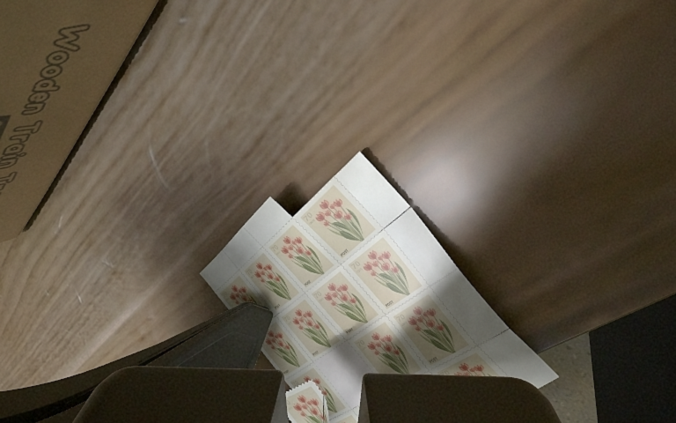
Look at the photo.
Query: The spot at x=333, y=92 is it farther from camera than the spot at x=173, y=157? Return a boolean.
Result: false
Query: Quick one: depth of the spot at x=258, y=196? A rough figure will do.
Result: 18 centimeters
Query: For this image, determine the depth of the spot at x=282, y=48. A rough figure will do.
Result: 16 centimeters
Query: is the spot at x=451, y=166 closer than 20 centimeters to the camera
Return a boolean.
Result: true
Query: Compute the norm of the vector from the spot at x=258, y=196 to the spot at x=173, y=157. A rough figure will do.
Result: 4 centimeters
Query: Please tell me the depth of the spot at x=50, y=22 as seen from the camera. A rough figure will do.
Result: 14 centimeters
